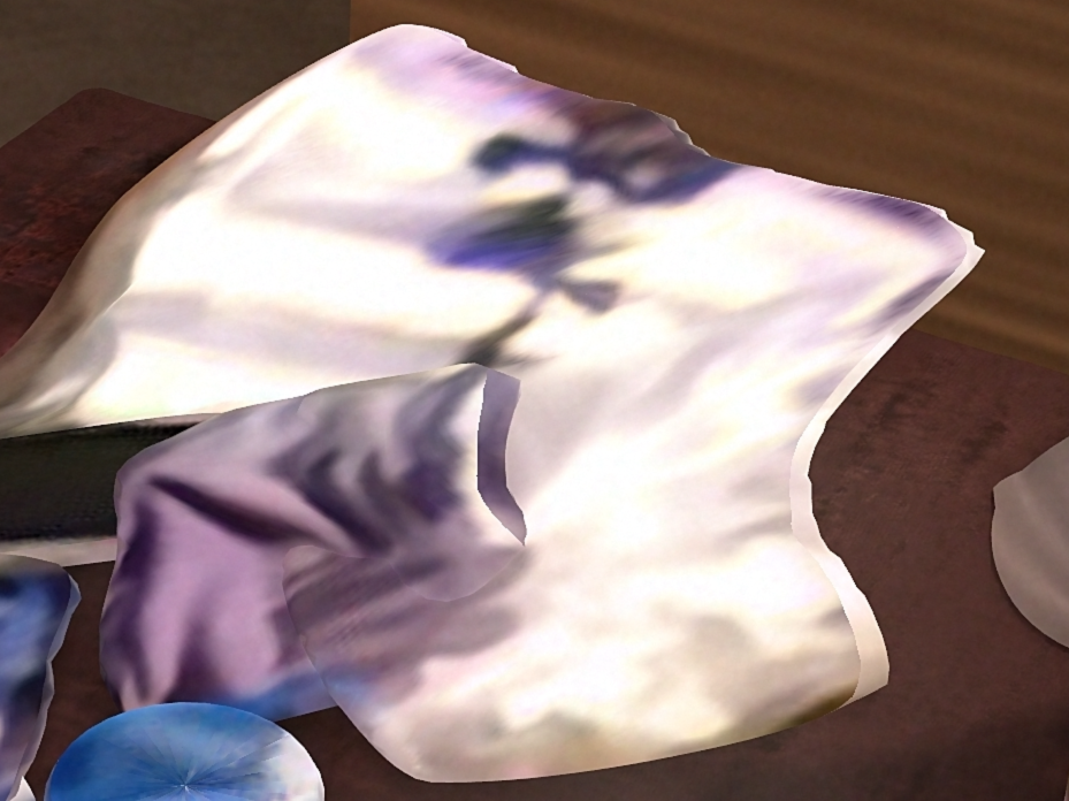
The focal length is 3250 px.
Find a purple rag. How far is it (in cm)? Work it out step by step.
Location: (442, 516)
Endpoints: (108, 586), (523, 516)
Size in the image = √((523 − 108)² + (586 − 516)²) = 421 px
Physical size ≈ 14.1 cm
Depth = focal length × physical size / size in the image = 3250 × 14.1 / 421 = 108.8 cm
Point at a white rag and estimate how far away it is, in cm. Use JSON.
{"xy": [521, 257], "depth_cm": 122.0}
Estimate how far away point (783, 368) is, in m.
1.132
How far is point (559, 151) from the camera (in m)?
1.275
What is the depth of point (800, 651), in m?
1.025
